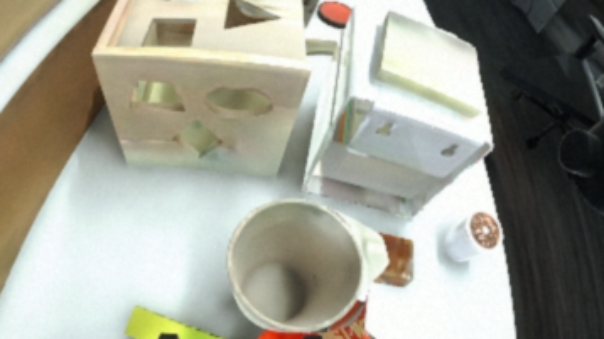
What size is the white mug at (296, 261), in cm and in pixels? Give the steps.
Real span ≈ 8.1 cm
Edge pixels: (244, 216), (350, 308)
Span in the image = √((350 − 244)² + (308 − 216)²) = 140 px
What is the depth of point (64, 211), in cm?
30.1
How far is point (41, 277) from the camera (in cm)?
27.5
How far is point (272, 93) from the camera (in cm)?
24.0
